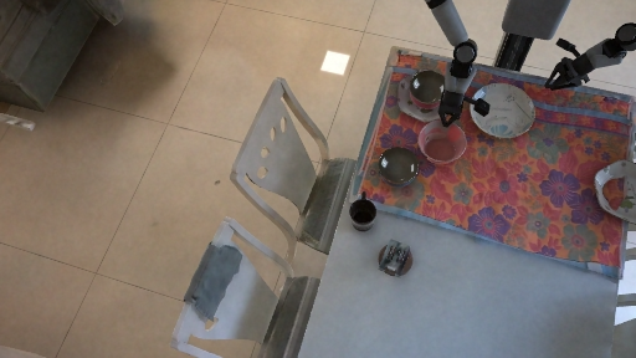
1. What depth does the camera see the chair located at (307,187) at?
2.01 metres
2. ok so the grey rag located at (204,285) and the light pink patterned bowl located at (442,148), which one is further away from the camera in this shot
the light pink patterned bowl
3. What distance is the metal bowl located at (399,164) from the camera at?
1.73 metres
4. Say the depth of the spot at pixel (132,100).
2.83 metres
5. How far off is the light pink patterned bowl located at (442,148) from the white angular plate located at (625,168)?
0.54 metres
6. What is the true 3D distance from the spot at pixel (542,11) to the chair located at (307,187)?
0.95 metres
7. Taking depth into account, what's the distance between the metal bowl located at (399,164) and the grey rag located at (204,285)?
0.69 metres
